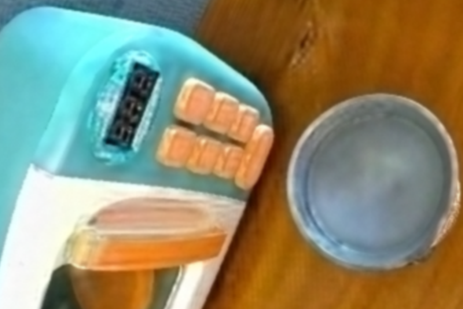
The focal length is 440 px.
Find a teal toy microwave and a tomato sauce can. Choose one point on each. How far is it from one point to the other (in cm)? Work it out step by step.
Teal toy microwave: at (128, 170), depth ≈ 17.1 cm
Tomato sauce can: at (370, 154), depth ≈ 17.1 cm
Offset in the image plane ≈ 9.8 cm
Depth offset = 17.1 − 17.1 = 0.0 cm
Total distance = √(offset in the image plane² + depth offset²) = √(9.8² + 0.0²) = 9.8 cm
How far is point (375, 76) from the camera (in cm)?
24.5
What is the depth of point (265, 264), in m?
0.262
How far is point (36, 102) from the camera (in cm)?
15.0
